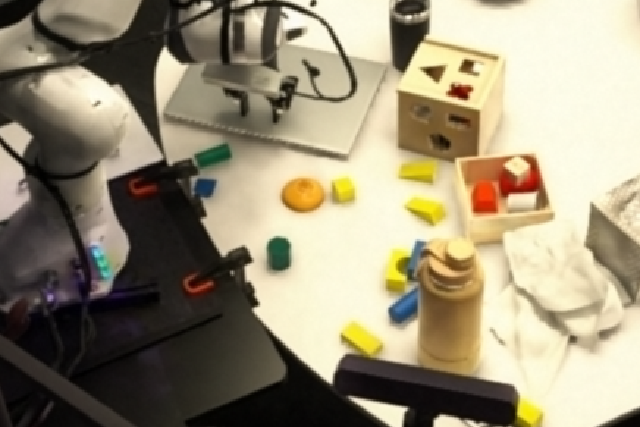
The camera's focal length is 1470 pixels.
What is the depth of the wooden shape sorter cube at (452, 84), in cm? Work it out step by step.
Real size ≈ 19.5 cm
Edges: (436, 158), (462, 44)
Apparent size = sqrt((462 - 436)^2 + (158 - 44)^2) = 117 px
Depth = focal length * real size / apparent size = 1470 * 19.5 / 117 = 245.0 cm
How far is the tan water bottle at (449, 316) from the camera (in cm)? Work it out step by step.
Real size ≈ 9.0 cm
Edges: (418, 315), (482, 318)
Apparent size = sqrt((482 - 418)^2 + (318 - 315)^2) = 64 px
Depth = focal length * real size / apparent size = 1470 * 9.0 / 64 = 206.7 cm
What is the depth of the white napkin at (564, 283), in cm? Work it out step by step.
Real size ≈ 20.4 cm
Edges: (529, 226), (598, 339)
Apparent size = sqrt((598 - 529)^2 + (339 - 226)^2) = 132 px
Depth = focal length * real size / apparent size = 1470 * 20.4 / 132 = 227.2 cm
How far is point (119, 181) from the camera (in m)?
2.315
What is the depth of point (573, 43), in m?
2.616
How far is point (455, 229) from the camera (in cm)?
235.5
